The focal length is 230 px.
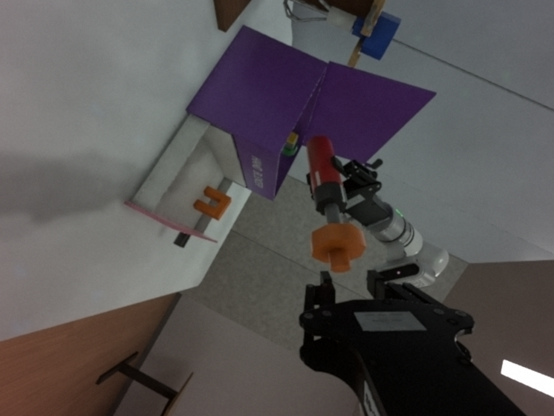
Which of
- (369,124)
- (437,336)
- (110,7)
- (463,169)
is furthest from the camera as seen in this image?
(463,169)

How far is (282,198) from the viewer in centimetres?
118.8

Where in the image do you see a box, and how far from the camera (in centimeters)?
(243,93), 27.2 centimeters

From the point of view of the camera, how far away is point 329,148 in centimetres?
30.1

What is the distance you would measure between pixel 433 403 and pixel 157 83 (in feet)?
0.90

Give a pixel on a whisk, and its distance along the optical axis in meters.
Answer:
(347,21), 0.233 meters

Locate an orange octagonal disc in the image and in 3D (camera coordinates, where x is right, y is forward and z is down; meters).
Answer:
(345, 238), at (0.062, 0.206, 0.028)

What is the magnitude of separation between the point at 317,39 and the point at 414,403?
1.924 ft

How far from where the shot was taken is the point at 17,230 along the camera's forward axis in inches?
6.22

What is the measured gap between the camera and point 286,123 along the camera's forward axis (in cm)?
26.6

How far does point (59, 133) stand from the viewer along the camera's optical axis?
0.15 m

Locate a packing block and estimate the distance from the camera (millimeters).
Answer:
[216, 215], 385 millimeters

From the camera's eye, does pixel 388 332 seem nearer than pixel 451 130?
Yes

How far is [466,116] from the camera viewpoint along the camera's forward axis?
48.3 cm

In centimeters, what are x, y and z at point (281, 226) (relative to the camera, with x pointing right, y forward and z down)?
(2.2, 121.1, 9.9)

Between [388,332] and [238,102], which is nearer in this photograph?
[388,332]

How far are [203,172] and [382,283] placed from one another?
300 mm

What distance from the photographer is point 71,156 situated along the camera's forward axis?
169mm

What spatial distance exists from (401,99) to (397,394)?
1.097 ft

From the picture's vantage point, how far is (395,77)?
0.48 metres

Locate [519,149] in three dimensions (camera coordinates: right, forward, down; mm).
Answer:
(525, 495, -126)
